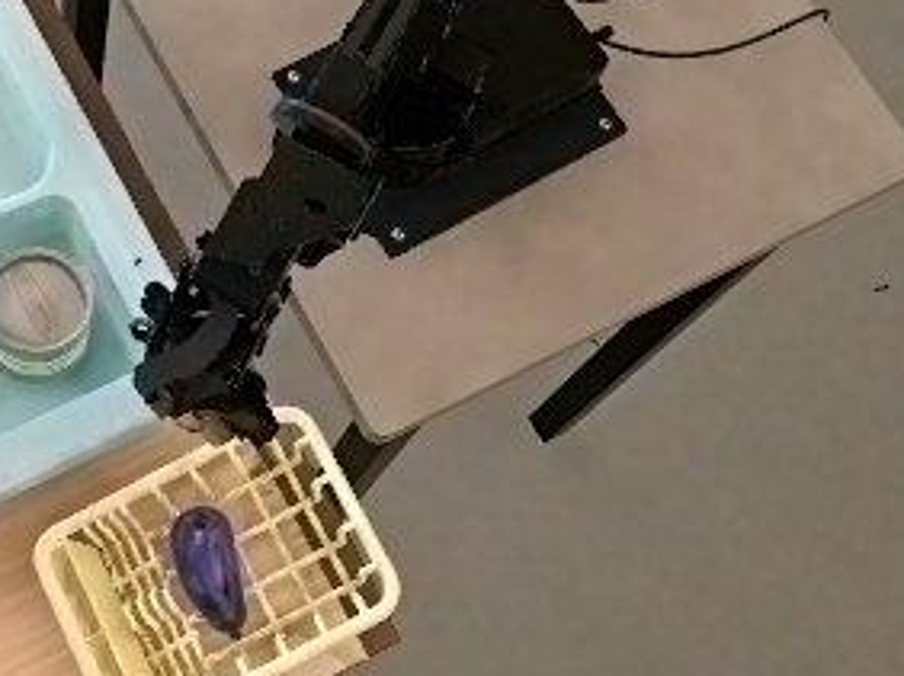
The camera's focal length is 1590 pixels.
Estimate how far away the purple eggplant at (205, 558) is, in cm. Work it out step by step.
Real size ≈ 7.2 cm
Edges: (195, 506), (219, 630)
Size in pixels = sqrt((219 - 195)^2 + (630 - 506)^2) = 126 px
Distance = focal length * real size / size in pixels = 1590 * 7.2 / 126 = 90.9 cm
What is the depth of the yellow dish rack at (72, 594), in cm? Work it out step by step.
Real size ≈ 18.1 cm
Edges: (71, 649), (358, 500)
Size in pixels = sqrt((358 - 71)^2 + (649 - 500)^2) = 323 px
Distance = focal length * real size / size in pixels = 1590 * 18.1 / 323 = 89.1 cm
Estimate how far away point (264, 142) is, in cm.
109.5
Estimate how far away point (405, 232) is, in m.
1.07
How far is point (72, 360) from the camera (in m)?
0.94
